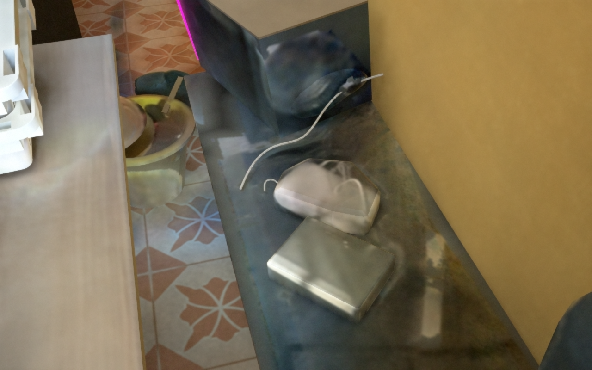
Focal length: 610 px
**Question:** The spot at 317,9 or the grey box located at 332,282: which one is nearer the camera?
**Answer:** grey box located at 332,282

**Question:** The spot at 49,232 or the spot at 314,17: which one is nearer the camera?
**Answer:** spot at 49,232

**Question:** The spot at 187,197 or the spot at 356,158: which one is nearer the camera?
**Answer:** spot at 356,158

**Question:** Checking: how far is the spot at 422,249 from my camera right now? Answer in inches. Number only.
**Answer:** 39.7

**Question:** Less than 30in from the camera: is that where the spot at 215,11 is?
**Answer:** nope

